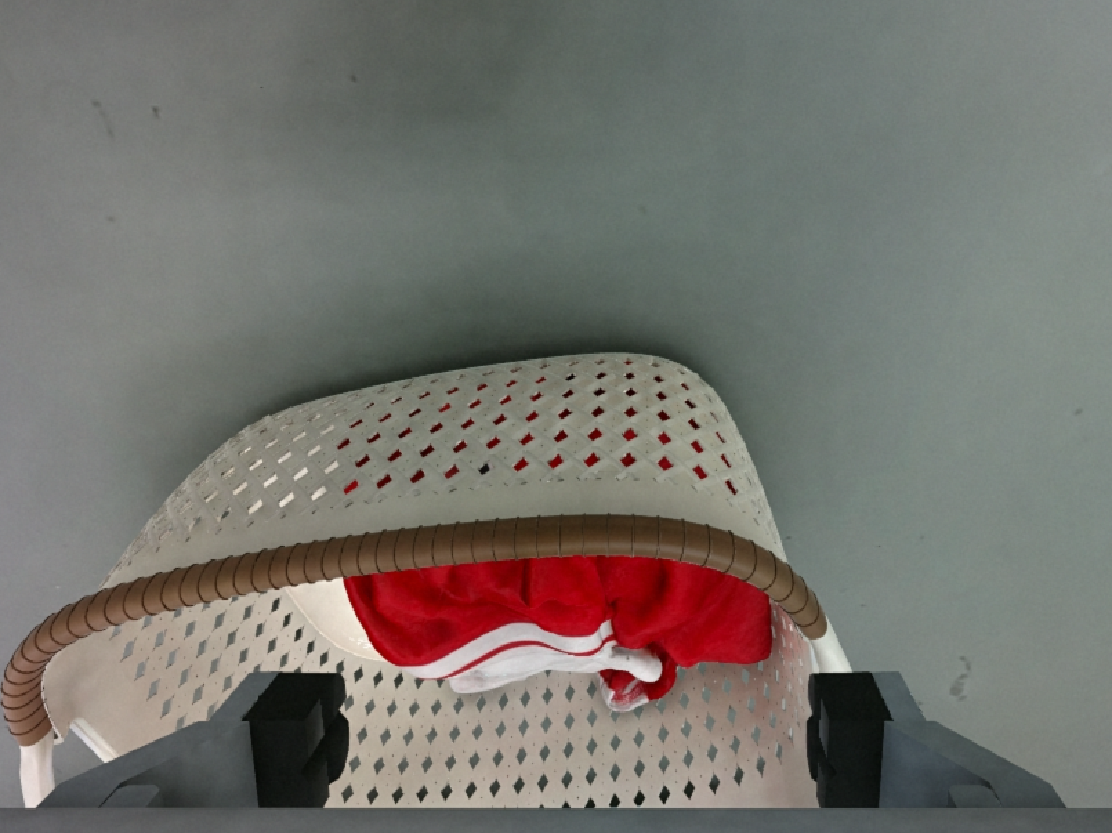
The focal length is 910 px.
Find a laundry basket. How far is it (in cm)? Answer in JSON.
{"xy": [278, 493], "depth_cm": 32.8}
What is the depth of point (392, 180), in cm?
36.2
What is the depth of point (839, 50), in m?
0.336
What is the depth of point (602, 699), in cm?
48.2
